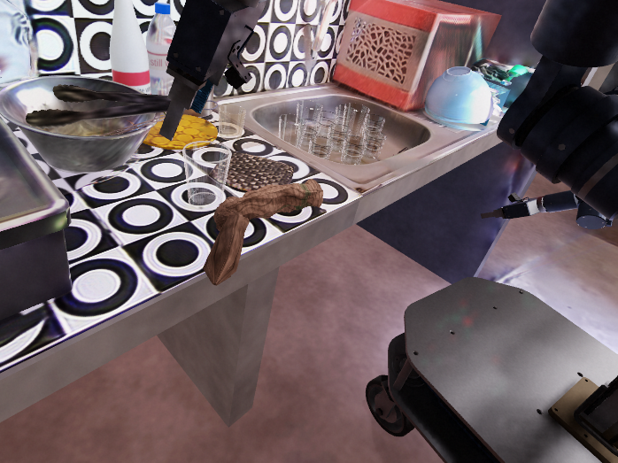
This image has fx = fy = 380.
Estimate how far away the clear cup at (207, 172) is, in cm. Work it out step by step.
Actual span ≈ 10.7 cm
Edge pixels: (207, 140), (207, 210)
Span in pixels = 210 - 140 = 70 px
Depth = focal length · actual span / span in pixels = 380 · 10.7 / 70 = 58.1 cm
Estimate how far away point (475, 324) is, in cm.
101.2
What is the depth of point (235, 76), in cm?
45.4
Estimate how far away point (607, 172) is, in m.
0.368
